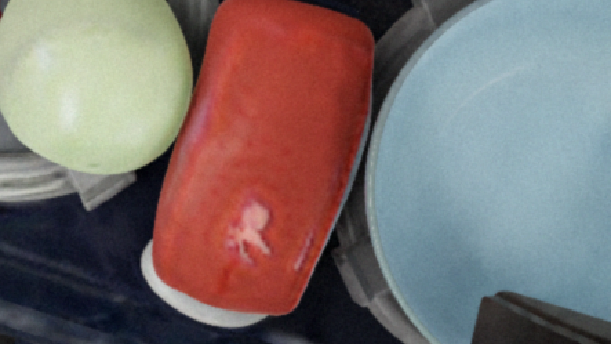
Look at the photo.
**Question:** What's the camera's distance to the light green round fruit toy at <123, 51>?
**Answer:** around 18.5 centimetres

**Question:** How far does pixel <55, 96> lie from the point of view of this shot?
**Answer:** around 18.2 centimetres

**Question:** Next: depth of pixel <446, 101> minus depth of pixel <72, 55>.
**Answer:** around 4.0 centimetres

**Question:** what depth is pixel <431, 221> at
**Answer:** around 22.4 centimetres

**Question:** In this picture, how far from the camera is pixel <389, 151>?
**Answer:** around 21.7 centimetres

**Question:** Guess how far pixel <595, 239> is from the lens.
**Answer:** around 22.8 centimetres

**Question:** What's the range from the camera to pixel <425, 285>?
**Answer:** around 21.9 centimetres

